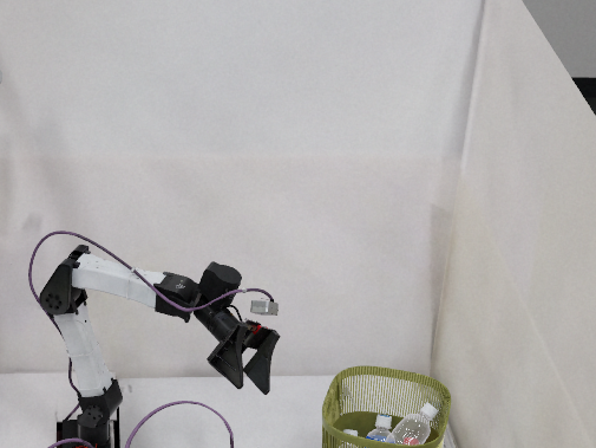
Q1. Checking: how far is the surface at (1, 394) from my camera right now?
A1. 3.28 m

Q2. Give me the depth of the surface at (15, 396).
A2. 3.28 m

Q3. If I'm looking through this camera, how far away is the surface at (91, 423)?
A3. 3.04 m

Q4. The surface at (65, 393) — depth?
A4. 3.30 m

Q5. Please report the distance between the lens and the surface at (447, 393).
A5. 2.87 m

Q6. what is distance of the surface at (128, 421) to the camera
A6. 3.23 m

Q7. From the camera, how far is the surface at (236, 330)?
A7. 2.77 m

